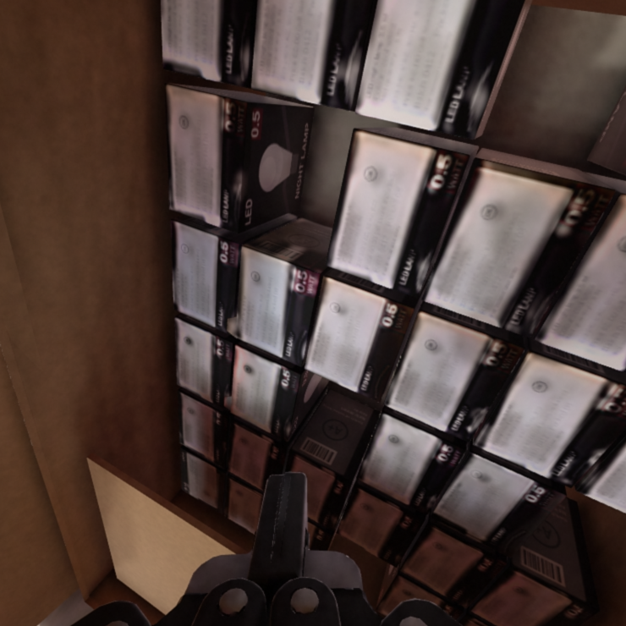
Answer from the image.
distance between the point at (71, 48) and the point at (430, 535) (cm) ... 24.7
the point at (71, 48) z distance from camera (cm) ... 11.6
viewer distance to the point at (333, 320) (cm) ... 15.4
depth excess of the point at (430, 535) over the point at (271, 265) (cm) ... 2.8
depth order the point at (449, 202) vs the point at (142, 466) - farther ... point at (142, 466)
the point at (31, 469) camera distance (cm) ... 16.3
